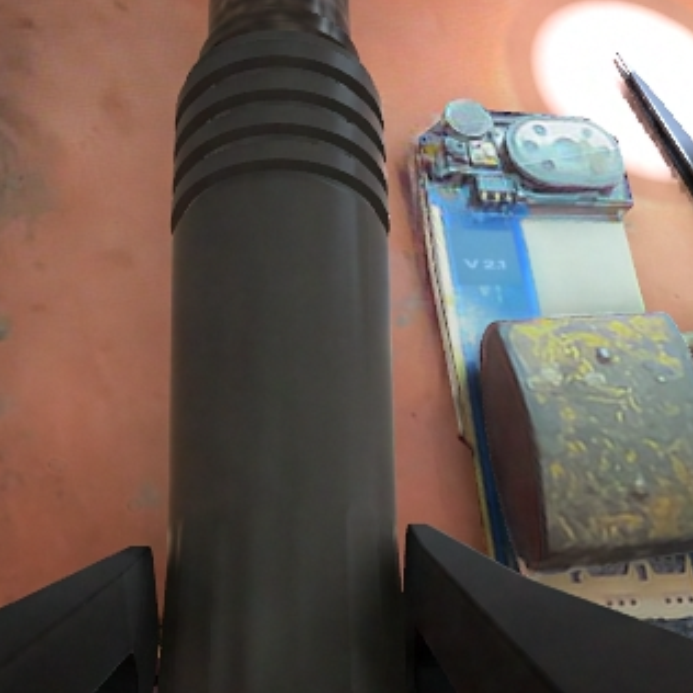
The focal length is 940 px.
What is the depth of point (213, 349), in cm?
11.9
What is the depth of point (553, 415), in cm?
17.4
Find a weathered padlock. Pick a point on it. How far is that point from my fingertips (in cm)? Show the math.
Where the fingertips would meet: pixel (279, 579), depth ~ 11.9 cm
Weathered padlock: pixel (604, 398), depth ~ 17.8 cm
Ahead = object depth - fingertip depth = 17.8 - 11.9 = 5.9 cm
Right of the fingertips ~ 5.9 cm
Down from the fingertips ~ -2.8 cm
Distance = sqrt(ahead**2 + right**2 + down**2) = sqrt(5.9**2 + 5.9**2 + (-2.8)**2) = 8.8 cm
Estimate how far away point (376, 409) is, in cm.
12.1
